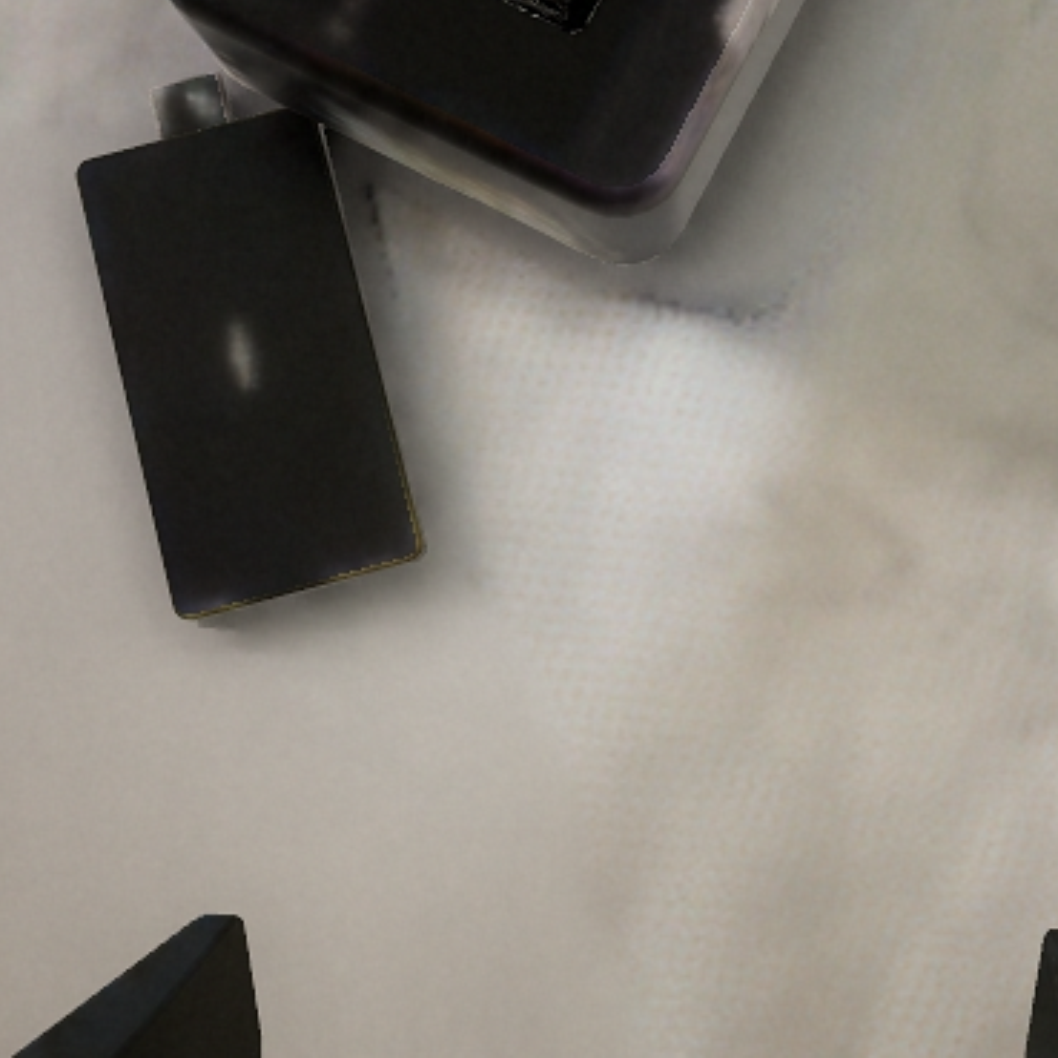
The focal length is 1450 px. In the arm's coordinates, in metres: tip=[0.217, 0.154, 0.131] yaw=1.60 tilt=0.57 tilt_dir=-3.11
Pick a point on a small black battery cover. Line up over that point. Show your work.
Small black battery cover: at (245, 236)
Where the gripper would land: (658, 867)
Gap right in the picture ~ -0.049 m
Gap up in the picture ~ 0.072 m
Picture right, in the arm's axes = (cos(yaw), sin(yaw)) = (cos(1.60), sin(1.60)) = (-0.029, 1.000)
Picture up, in the arm's axes = (-sin(yaw), cos(yaw)) = (-1.000, -0.029)
Move = gap right * picture right + gap up * picture up = -0.049 * (-0.029, 1.000) + 0.072 * (-1.000, -0.029) = (-0.071, -0.051) m
Goal = tip + move = (0.217, 0.154) + (-0.071, -0.051) = (0.146, 0.103) m
Distance to move = sqrt((-0.071)**2 + (-0.051)**2) = 0.087 m
Lined up to begin with (within 0.02 m)? 0.087 >= 0.02, so no
